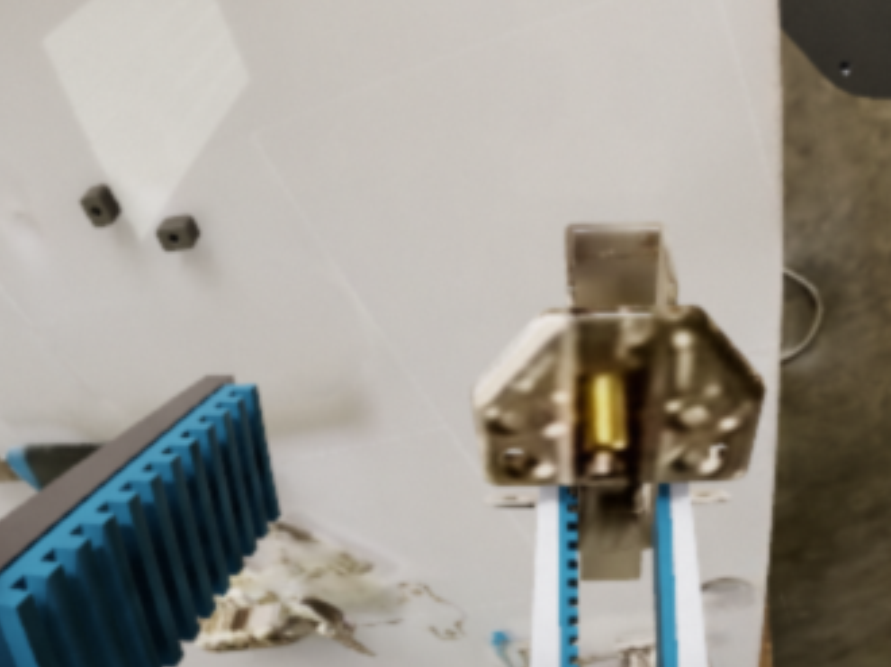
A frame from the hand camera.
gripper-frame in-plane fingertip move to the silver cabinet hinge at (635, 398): 1.0 cm right, 1.5 cm down.
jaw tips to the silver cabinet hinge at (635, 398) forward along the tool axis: 5.6 cm.
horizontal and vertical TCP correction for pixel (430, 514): 6.3 cm left, 13.8 cm down.
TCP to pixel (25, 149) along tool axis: 15.2 cm.
